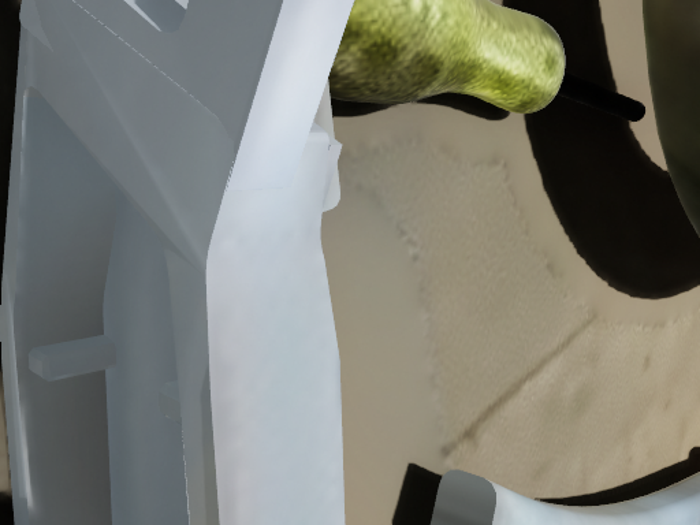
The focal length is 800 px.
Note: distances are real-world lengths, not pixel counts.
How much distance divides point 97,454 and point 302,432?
2.24 inches

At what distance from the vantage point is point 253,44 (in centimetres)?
6.7

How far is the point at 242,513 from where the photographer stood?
0.277 ft

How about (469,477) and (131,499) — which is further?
(469,477)

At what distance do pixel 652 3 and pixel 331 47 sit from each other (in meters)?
0.13

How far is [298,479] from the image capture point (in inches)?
3.51

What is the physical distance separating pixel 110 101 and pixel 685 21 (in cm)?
12.9

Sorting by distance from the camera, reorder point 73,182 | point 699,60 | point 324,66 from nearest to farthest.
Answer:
point 324,66
point 73,182
point 699,60

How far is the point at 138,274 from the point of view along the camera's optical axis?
111mm

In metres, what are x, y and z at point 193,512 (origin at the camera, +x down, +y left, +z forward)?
(0.027, 0.017, 0.086)

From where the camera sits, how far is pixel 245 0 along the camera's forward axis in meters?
0.07

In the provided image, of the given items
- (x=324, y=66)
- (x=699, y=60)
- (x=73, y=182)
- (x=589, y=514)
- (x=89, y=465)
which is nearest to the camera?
(x=324, y=66)

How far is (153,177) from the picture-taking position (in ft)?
0.26

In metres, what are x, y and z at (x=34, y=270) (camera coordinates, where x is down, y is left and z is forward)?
(0.001, 0.045, 0.115)

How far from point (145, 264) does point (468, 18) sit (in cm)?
8.2

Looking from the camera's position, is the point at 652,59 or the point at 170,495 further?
the point at 652,59

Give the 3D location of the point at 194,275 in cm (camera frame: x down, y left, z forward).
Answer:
(0.1, 1.5, 7.8)

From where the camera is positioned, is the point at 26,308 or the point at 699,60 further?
the point at 699,60

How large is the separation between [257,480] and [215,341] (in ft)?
0.06

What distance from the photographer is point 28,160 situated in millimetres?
102

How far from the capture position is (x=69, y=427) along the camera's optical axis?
12.7cm

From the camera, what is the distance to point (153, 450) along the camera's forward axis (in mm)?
113
